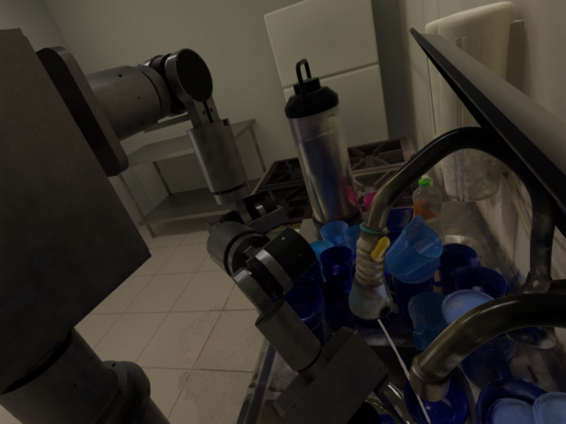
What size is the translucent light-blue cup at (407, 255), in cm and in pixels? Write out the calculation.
True size: about 11.2 cm
Endpoints: (392, 271), (433, 230)
Size in pixels = sqrt((433 - 392)^2 + (271 - 230)^2) = 58 px
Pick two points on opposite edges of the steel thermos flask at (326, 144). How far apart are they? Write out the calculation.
True size: about 13.9 cm
Endpoints: (297, 152), (345, 140)
Size in pixels = sqrt((345 - 297)^2 + (152 - 140)^2) = 49 px
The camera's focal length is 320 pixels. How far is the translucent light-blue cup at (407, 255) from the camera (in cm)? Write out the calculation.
Distance from the camera = focal length * true size / size in pixels = 320 * 11.2 / 58 = 61.8 cm
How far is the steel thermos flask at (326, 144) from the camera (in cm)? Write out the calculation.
Distance from the camera = focal length * true size / size in pixels = 320 * 13.9 / 49 = 90.8 cm
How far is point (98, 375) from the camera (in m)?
0.428
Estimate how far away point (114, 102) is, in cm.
45.5
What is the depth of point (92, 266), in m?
0.389
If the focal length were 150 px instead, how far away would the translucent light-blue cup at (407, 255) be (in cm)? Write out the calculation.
Distance from the camera = focal length * true size / size in pixels = 150 * 11.2 / 58 = 29.0 cm
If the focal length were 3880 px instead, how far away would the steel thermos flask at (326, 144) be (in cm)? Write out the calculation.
Distance from the camera = focal length * true size / size in pixels = 3880 * 13.9 / 49 = 1100.7 cm
